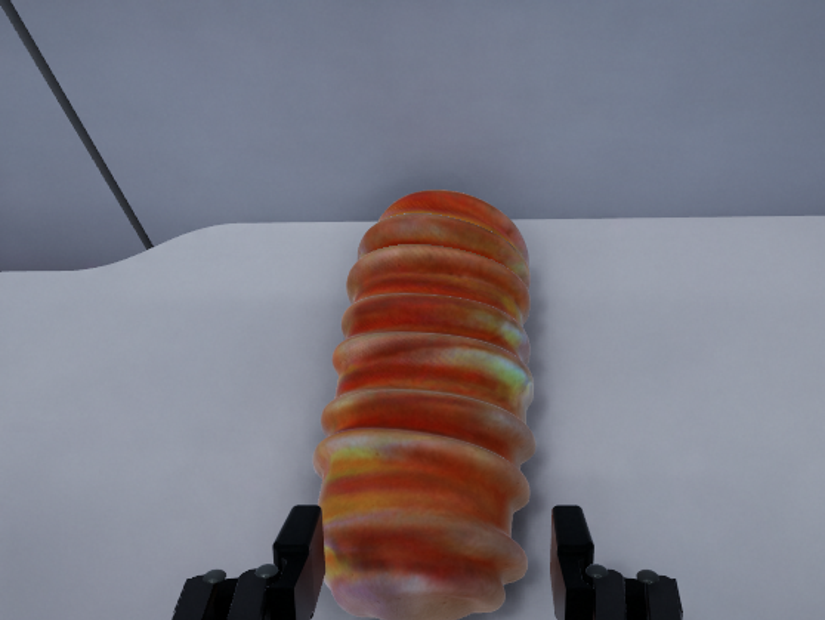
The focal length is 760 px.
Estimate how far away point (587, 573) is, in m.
0.154
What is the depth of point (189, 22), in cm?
24.3
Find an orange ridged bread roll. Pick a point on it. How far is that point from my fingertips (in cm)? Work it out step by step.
Where the fingertips would meet: at (437, 543), depth ~ 17.9 cm
Orange ridged bread roll: at (394, 452), depth ~ 21.5 cm
Ahead = object depth - fingertip depth = 21.5 - 17.9 = 3.6 cm
Right of the fingertips ~ -1.4 cm
Down from the fingertips ~ -1.7 cm
Straight-line distance = sqrt(ahead**2 + right**2 + down**2) = sqrt(3.6**2 + (-1.4)**2 + (-1.7)**2) = 4.2 cm
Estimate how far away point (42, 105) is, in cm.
27.1
